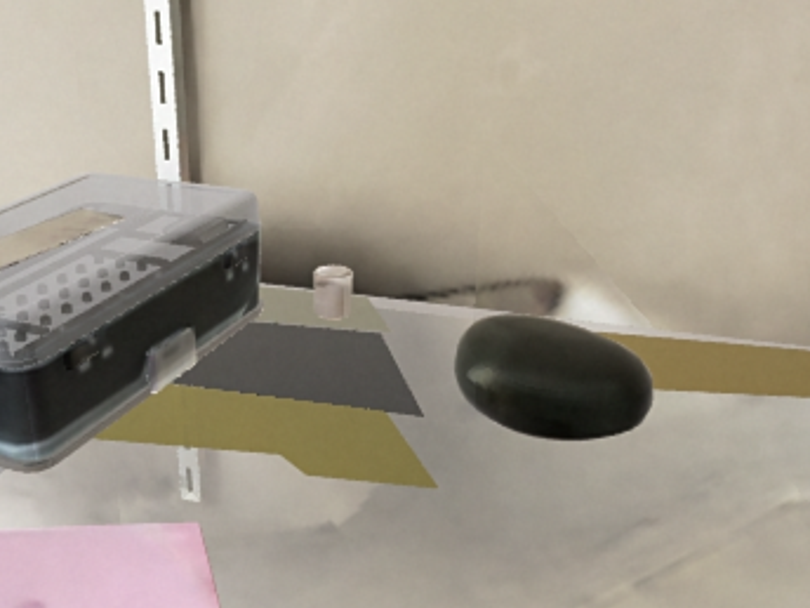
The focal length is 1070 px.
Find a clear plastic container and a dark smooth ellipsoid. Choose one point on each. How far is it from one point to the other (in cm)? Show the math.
Clear plastic container: at (55, 359), depth ≈ 33.9 cm
Dark smooth ellipsoid: at (573, 401), depth ≈ 33.8 cm
Difference in the image plane ≈ 16.4 cm
Depth difference = 33.9 - 33.8 = 0.1 cm
Straight-line distance = sqrt(difference in the image plane^2 + depth difference^2) = sqrt(16.4^2 + 0.1^2) = 16.4 cm
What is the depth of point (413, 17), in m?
0.436
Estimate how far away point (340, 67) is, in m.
0.456
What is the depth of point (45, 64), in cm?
51.2
